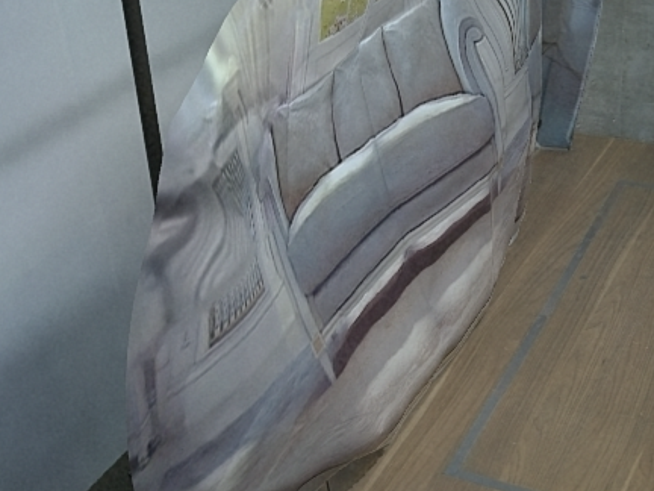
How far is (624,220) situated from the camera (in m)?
2.335

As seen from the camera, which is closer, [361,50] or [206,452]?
[206,452]

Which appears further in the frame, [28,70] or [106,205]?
[106,205]

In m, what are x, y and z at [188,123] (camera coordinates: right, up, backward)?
(-0.149, 0.131, -1.197)

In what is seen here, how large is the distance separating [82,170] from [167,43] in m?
0.420

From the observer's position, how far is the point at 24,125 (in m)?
2.247

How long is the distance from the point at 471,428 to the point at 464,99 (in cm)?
54.3

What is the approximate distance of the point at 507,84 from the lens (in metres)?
1.962

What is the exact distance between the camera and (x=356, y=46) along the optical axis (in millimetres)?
1642

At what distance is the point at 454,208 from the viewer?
73.25 inches

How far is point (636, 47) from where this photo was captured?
2578 millimetres

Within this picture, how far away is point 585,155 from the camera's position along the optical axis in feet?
8.591

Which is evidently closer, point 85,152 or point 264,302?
point 264,302

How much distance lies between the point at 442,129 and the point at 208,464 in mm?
753

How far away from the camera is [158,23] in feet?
8.585

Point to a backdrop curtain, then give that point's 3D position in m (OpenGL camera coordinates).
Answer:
[345,114], at (0.028, 0.193, -1.646)

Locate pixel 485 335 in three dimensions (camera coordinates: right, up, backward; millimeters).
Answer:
(282, -160, -2003)

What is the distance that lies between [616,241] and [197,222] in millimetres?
1265
